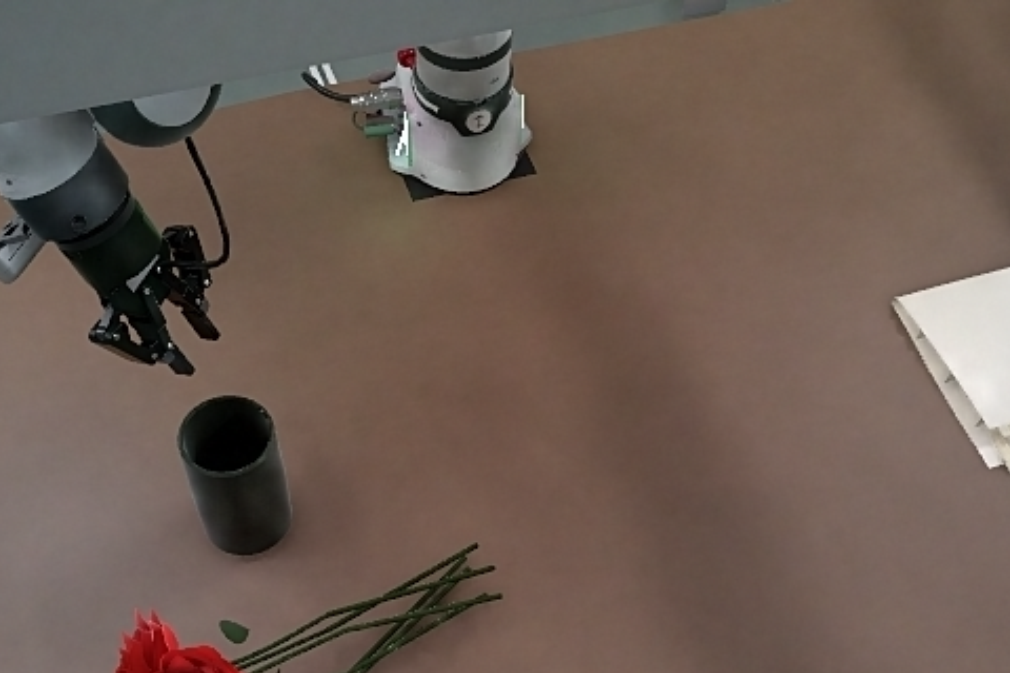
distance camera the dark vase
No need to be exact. 1.3 meters
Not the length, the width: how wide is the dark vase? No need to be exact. 0.1 meters
